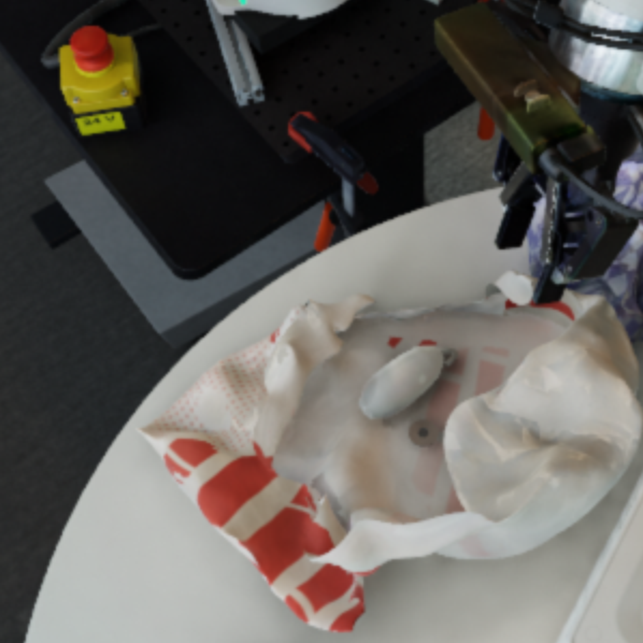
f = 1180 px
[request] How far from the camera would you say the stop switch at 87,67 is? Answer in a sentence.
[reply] The distance from the camera to the stop switch at 87,67 is 1.153 meters.
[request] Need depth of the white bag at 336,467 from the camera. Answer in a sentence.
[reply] The white bag at 336,467 appears at a camera distance of 0.949 meters.
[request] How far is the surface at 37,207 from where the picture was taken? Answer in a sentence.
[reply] The surface at 37,207 is at a depth of 2.110 meters.
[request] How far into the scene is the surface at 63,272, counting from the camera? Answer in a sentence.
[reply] The distance from the camera to the surface at 63,272 is 2.032 meters.
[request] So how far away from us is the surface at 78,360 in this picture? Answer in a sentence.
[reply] The camera sees the surface at 78,360 at a depth of 1.936 meters.
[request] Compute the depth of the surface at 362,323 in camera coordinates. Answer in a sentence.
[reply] Seen from the camera, the surface at 362,323 lies at a depth of 1.057 meters.
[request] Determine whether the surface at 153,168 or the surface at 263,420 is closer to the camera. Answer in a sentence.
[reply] Checking the surface at 153,168 against the surface at 263,420, the one with less depth is the surface at 263,420.
